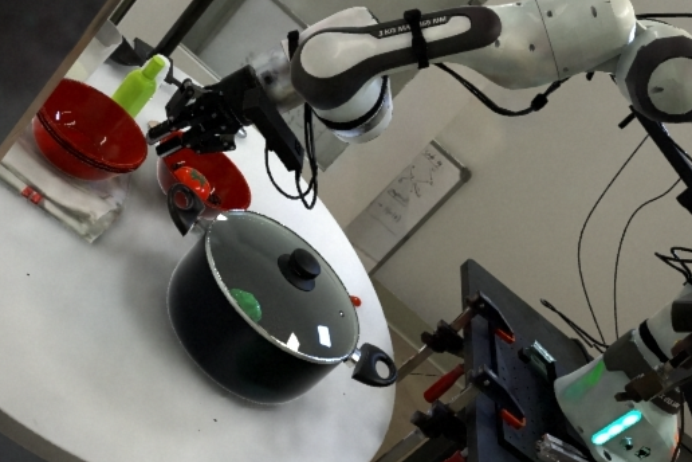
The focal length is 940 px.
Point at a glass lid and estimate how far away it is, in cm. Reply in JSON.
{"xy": [259, 277], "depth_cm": 114.0}
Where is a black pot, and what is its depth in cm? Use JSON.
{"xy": [278, 374], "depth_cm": 112.8}
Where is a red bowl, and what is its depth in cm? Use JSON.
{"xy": [74, 114], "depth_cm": 129.5}
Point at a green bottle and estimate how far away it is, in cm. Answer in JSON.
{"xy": [134, 85], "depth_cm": 137.8}
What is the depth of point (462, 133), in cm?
290.6
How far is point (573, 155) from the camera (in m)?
2.876
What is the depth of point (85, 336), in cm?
105.1
